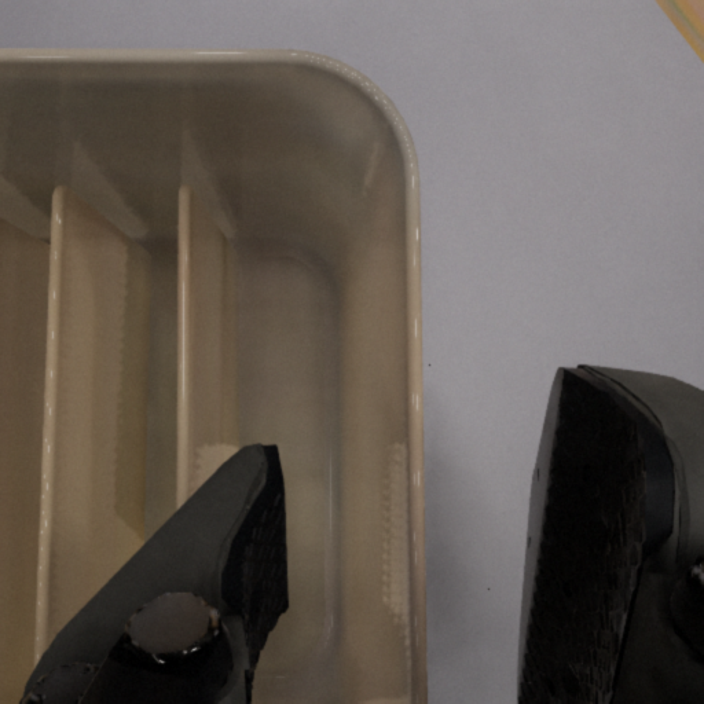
Input: Is the point at (90, 325) leftward or rightward of the gripper? Answer in a sentence.
Output: It's left for the point at (90, 325).
Input: For the gripper to line up with the point at (79, 131), what vertical move in the gripper's own frame is needed? Roughly is fine. Answer in a sentence.
Output: I'd say 2 inches up.
Input: How far ahead, along the approach direction, is the point at (184, 333) from the gripper fingers? Roughly is fine. Answer in a sentence.
Output: It's 1 inch.
Input: Operator check: the point at (184, 333) left or right of TCP? Tell me briefly.
Output: Going by the photo, left.
Input: Which direction, left or right, aligns the end effector with the point at (79, 131)? Tell me briefly.
Output: Going by the photo, left.
